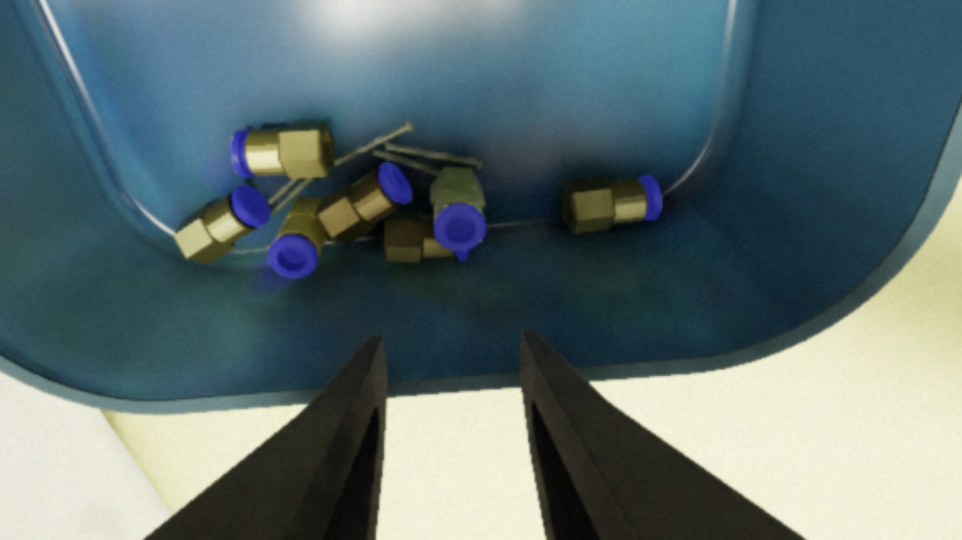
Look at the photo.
> the pipe connector @ column 449, row 191, width
about 15 millimeters
> Compute the depth of the pipe connector @ column 449, row 191 in camera coordinates.
about 153 millimeters
